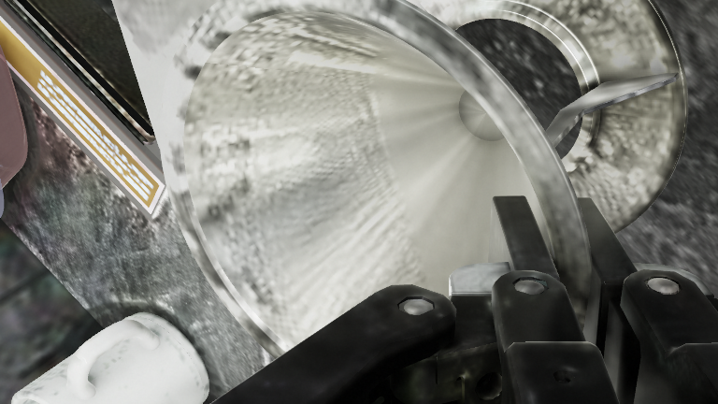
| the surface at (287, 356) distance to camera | 11 centimeters |
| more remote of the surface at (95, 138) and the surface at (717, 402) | The surface at (95, 138) |
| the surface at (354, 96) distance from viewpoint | 20 centimeters |
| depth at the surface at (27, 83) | 46 centimeters |
